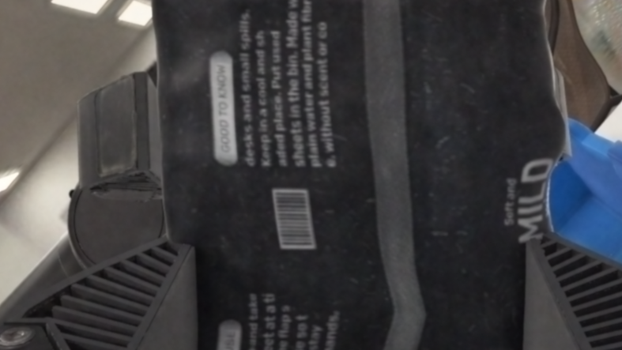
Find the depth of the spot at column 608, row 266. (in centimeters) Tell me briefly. It's roughly 14.9cm from the lens.
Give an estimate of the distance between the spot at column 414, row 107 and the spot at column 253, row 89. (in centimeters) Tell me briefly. Best guess: 3.1cm.
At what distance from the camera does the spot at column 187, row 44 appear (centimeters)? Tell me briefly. About 15.9cm.
